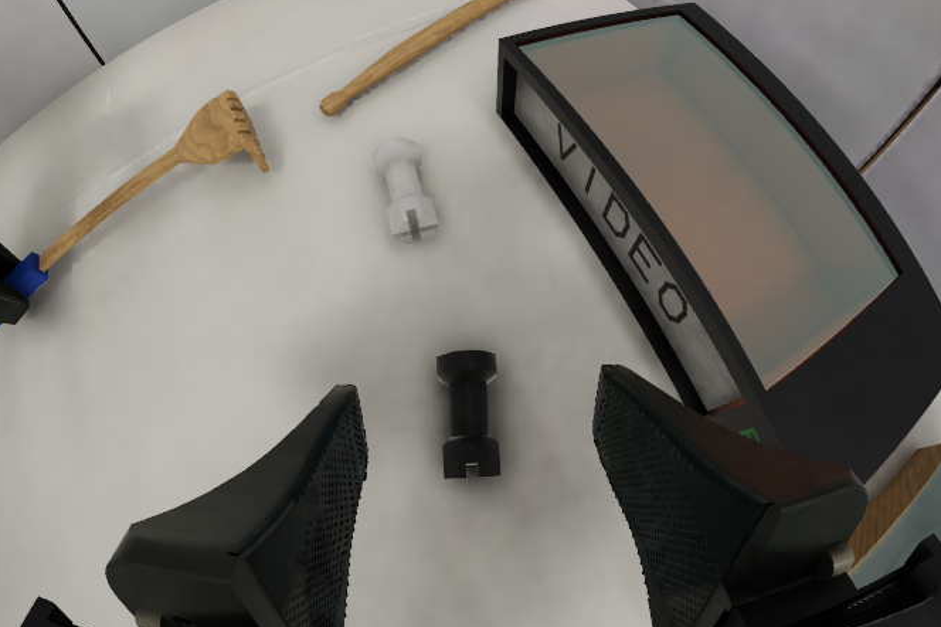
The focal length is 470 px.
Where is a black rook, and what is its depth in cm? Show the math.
Position in the image: (472, 386)
Edge pixels: (465, 350), (471, 465)
Apparent size = √((471 - 465)² + (465 - 350)²) = 115 px
True size ≈ 4.0 cm
Depth = focal length × true size / apparent size = 470 × 4.0 / 115 = 16.3 cm
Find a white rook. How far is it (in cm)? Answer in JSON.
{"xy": [403, 189], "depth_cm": 20.0}
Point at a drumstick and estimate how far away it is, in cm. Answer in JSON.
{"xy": [369, 77], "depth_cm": 24.0}
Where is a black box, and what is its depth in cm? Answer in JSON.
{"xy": [717, 287], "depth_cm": 14.5}
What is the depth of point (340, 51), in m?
0.267
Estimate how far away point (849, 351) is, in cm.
12.9
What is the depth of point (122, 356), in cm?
19.9
